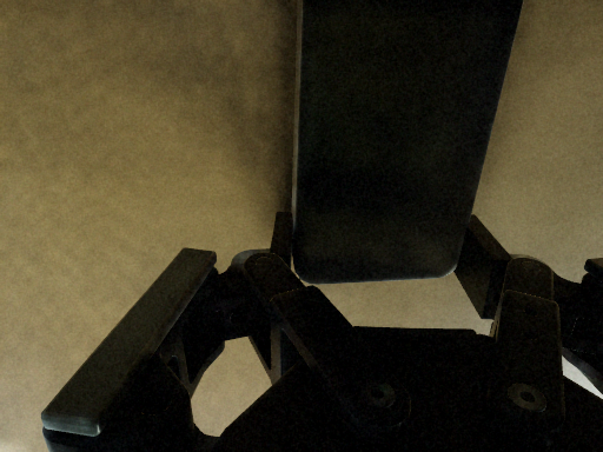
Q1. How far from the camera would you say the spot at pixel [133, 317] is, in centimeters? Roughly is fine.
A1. The spot at pixel [133, 317] sits about 9 cm away.

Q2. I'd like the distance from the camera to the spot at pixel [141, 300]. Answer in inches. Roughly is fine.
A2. Depth: 4 in.

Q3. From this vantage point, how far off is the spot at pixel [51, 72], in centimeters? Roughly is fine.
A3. I'd estimate 13 cm.

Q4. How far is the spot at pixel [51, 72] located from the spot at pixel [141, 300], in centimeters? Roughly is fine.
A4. Approximately 9 cm.

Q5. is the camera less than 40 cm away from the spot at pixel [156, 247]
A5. yes

